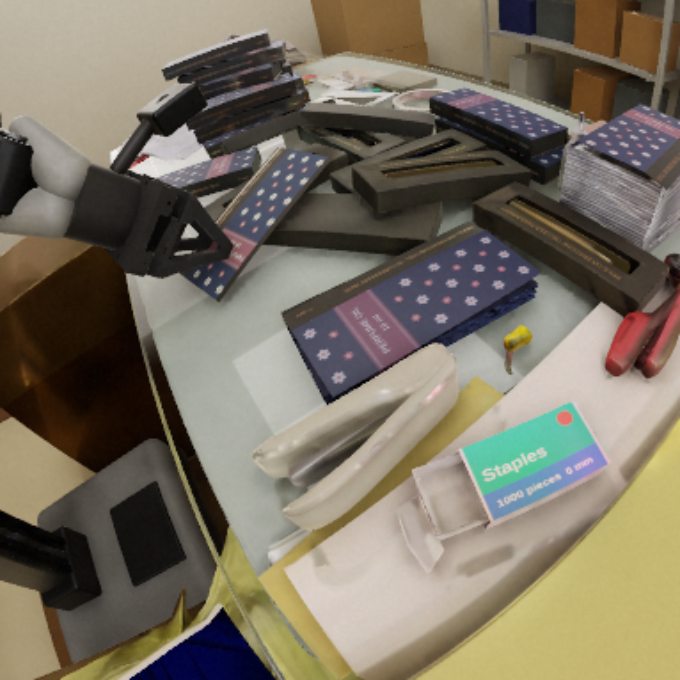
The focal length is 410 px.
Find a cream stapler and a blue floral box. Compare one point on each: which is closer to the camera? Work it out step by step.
Cream stapler: at (332, 435), depth ≈ 21.1 cm
Blue floral box: at (258, 199), depth ≈ 35.7 cm
Compare the depths: 21.1 < 35.7
Closer to the camera: cream stapler
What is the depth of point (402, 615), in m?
0.162
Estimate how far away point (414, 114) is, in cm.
44.5
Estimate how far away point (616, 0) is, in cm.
105.4
